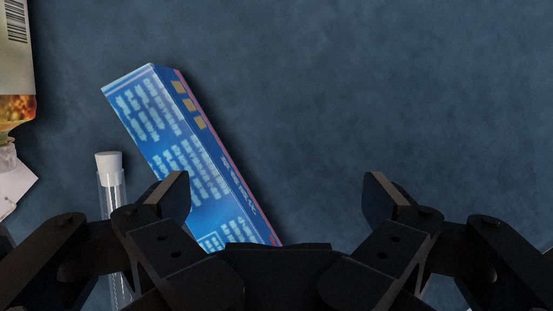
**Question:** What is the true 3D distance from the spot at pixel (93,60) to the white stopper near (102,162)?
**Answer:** About 8.4 centimetres

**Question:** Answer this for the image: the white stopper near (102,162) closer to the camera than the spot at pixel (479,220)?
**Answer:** No

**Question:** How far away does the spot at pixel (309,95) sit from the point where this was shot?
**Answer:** About 25.3 centimetres

